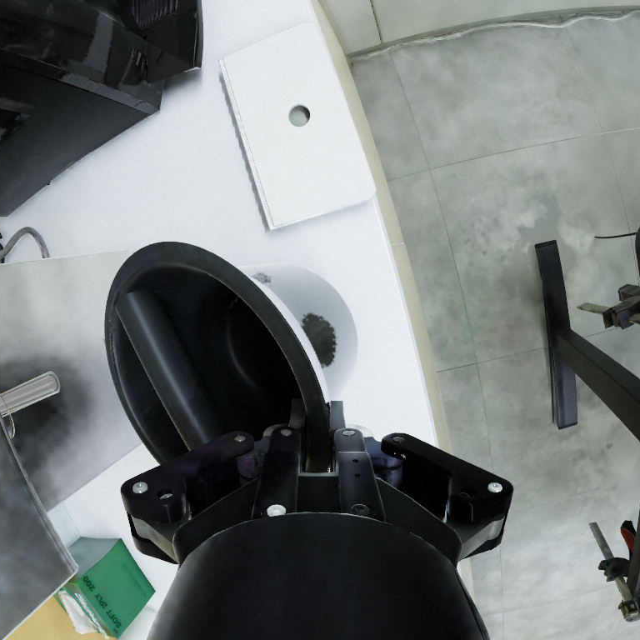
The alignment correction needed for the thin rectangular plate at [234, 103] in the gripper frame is 7.6cm left and 21.2cm up.
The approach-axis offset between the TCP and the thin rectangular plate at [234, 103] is 16.4cm.
